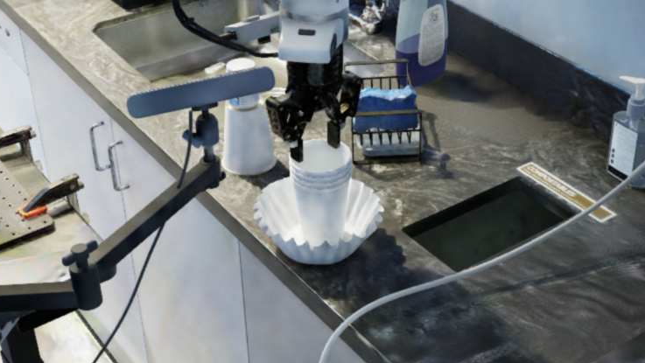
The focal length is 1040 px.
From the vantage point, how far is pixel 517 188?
1.63 m

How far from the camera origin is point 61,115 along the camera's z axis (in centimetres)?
219.0

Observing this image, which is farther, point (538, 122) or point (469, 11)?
point (469, 11)

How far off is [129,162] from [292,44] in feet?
2.45

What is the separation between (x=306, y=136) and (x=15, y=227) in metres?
0.48

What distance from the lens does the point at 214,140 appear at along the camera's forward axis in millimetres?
1262

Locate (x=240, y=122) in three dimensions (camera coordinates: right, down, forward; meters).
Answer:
(-0.126, -0.090, 1.602)

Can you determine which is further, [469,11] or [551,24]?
[469,11]

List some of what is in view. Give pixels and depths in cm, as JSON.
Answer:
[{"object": "clear dish soap bottle", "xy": [412, 45], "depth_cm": 181.3}, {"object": "black sponge holder", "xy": [366, 114], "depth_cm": 161.2}]

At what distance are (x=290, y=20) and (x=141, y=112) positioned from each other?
0.22 m

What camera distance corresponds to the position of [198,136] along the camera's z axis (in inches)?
49.49

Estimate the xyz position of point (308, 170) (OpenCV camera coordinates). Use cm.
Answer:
(-2.0, -1.6, 147.8)

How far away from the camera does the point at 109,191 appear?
2080 mm

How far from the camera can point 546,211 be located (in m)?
1.75

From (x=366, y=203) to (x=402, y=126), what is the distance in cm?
22.7

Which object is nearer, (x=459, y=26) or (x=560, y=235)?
(x=560, y=235)

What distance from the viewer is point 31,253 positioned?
5.195 feet

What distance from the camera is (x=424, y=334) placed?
4.345 feet
